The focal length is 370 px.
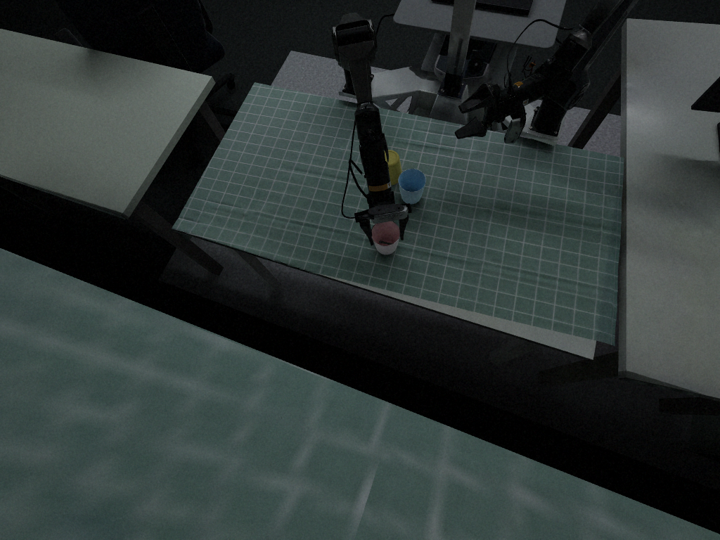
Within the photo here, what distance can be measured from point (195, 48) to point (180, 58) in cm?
11.7

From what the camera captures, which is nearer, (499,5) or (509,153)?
(509,153)

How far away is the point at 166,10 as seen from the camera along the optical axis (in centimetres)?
145.0

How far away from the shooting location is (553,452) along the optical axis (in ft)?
4.72

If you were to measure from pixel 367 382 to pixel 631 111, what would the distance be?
52.84 inches

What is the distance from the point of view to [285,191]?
1.12 meters

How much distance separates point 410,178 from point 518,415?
1.10 meters

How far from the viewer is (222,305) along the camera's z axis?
1.79 meters

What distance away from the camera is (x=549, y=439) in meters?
1.46

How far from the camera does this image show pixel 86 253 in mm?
1971

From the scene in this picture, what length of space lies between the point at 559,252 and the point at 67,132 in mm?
1657

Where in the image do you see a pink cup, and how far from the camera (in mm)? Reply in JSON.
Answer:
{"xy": [388, 230], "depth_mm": 998}

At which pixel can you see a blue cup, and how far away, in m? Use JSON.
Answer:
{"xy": [408, 178], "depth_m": 1.040}

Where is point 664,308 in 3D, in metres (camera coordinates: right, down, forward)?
(0.745, 0.094, 0.894)

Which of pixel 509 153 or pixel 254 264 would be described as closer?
pixel 509 153

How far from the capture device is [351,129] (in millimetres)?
1179

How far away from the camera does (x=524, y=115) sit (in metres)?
0.81

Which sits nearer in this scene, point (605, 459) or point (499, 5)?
point (499, 5)

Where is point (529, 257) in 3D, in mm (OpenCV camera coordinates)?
(452, -33, 973)
